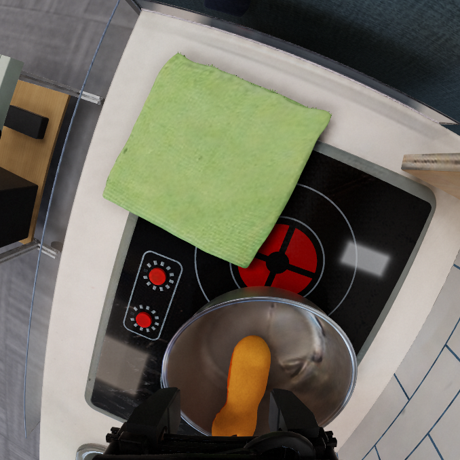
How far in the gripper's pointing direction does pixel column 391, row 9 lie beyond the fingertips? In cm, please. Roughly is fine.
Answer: 2 cm.
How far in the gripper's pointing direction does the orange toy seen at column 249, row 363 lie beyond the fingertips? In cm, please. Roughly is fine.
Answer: 3 cm.
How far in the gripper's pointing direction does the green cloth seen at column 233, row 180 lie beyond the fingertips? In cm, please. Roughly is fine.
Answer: 2 cm.
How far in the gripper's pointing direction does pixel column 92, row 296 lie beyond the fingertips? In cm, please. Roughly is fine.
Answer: 7 cm.
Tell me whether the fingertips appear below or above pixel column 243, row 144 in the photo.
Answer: Below.
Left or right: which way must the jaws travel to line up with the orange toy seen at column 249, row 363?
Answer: Right.
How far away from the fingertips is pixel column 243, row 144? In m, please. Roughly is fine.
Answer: 0.15 m.
